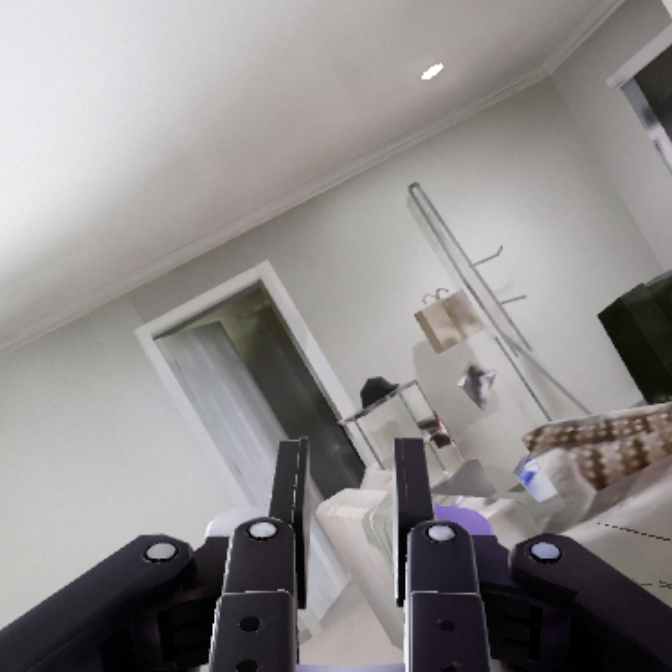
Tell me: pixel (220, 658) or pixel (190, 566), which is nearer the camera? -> pixel (220, 658)
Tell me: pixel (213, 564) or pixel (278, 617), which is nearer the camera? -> pixel (278, 617)
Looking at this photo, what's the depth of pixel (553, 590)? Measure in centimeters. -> 13.4 cm
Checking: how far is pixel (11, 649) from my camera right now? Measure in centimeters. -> 12.1 cm
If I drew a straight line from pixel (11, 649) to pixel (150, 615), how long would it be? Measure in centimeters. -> 2.6 cm
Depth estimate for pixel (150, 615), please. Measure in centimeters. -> 14.1 cm
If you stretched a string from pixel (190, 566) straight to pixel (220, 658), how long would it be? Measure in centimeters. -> 3.0 cm
